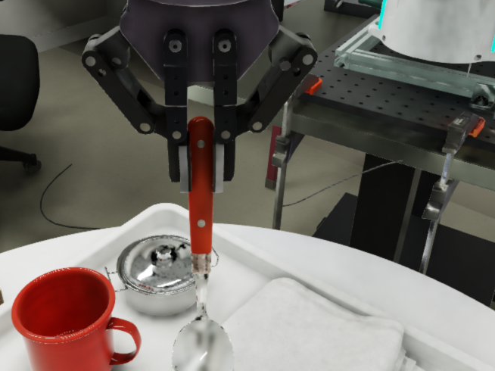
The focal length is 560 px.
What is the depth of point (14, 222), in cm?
191.0
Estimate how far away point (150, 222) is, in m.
0.72
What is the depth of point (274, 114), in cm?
32.2
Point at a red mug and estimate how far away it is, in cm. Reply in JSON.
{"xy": [68, 307], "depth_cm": 56.7}
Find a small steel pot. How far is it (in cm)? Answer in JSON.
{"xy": [184, 300], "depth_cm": 59.7}
